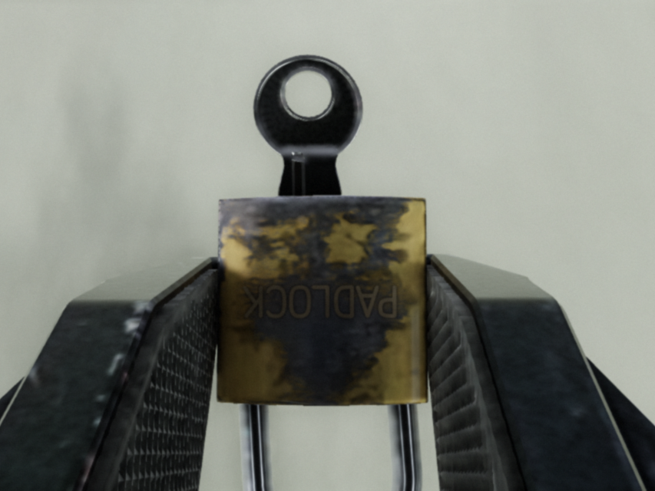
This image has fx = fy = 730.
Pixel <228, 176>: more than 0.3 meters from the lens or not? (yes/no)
No.
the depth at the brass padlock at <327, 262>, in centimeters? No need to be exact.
8 centimeters.
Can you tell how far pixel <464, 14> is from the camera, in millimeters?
157 millimeters.
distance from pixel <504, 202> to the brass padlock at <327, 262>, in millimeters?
79 millimeters.
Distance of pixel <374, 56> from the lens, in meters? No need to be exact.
0.15 meters.
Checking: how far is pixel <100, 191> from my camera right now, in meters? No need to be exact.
0.13 meters.
